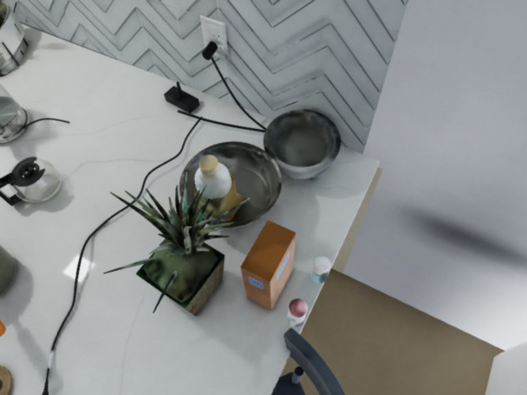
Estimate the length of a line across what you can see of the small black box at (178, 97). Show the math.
Physical span ≈ 11.2 cm
Endpoints: (169, 89), (194, 110)
Span in pixels = sqrt((194 - 169)^2 + (110 - 89)^2) = 33 px
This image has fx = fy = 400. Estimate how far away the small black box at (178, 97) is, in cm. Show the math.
Distance = focal length * physical span / span in pixels = 400 * 11.2 / 33 = 135.8 cm
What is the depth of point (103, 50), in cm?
146.4
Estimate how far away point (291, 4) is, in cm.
92.8
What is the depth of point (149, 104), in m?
1.346
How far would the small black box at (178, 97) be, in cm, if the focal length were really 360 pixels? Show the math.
Distance = focal length * physical span / span in pixels = 360 * 11.2 / 33 = 122.2 cm
